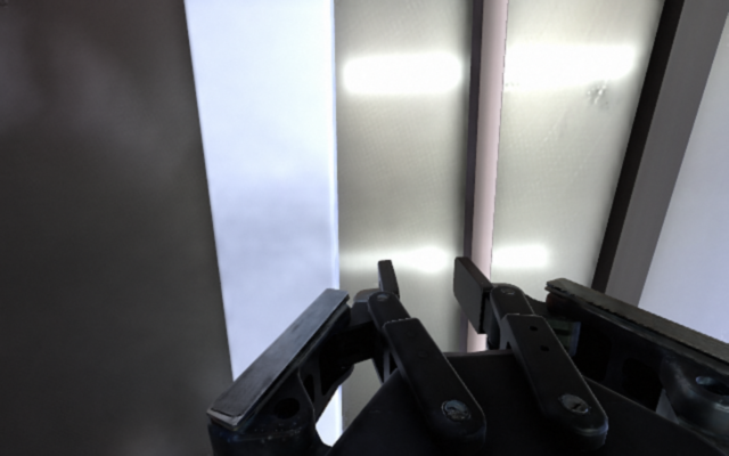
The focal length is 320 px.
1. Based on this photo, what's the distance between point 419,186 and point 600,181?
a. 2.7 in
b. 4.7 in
b
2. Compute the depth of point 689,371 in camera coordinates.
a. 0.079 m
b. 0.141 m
a
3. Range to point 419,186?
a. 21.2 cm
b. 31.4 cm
a
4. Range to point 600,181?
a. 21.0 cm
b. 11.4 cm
a
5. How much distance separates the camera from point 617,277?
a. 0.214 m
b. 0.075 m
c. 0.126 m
a
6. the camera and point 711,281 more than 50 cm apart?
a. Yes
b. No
b
